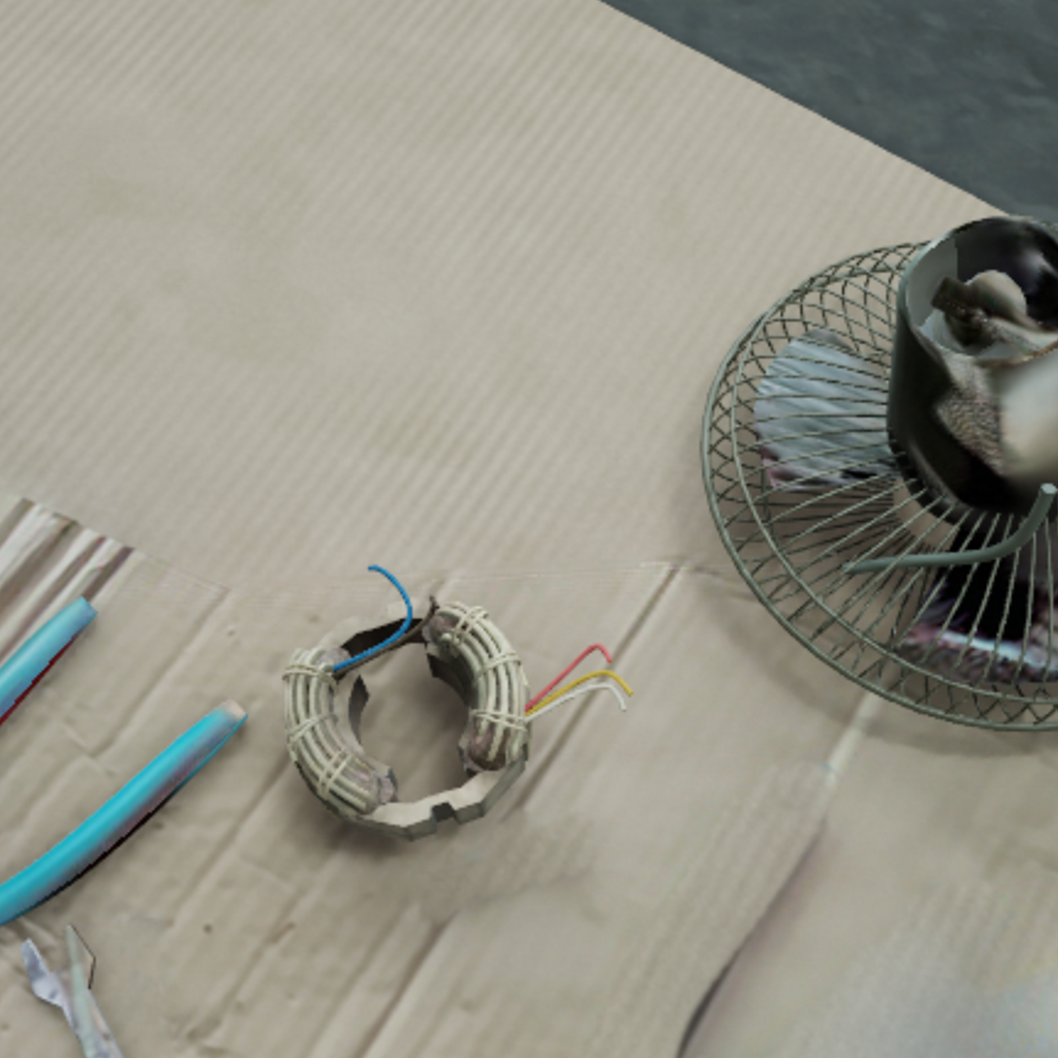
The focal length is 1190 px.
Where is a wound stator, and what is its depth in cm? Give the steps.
Pixel: (494, 752)
Edges: (381, 616), (508, 787)
Apparent size = √((508 − 381)² + (787 − 616)²) = 213 px
True size ≈ 8.5 cm
Distance from the camera = focal length × true size ÷ apparent size = 1190 × 8.5 ÷ 213 = 47.5 cm
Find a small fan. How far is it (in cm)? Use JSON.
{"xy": [997, 339], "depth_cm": 43.0}
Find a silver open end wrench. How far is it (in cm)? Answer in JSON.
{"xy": [57, 983], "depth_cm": 46.9}
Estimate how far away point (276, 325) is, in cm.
57.5
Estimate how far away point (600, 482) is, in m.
0.55
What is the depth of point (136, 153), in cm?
60.4
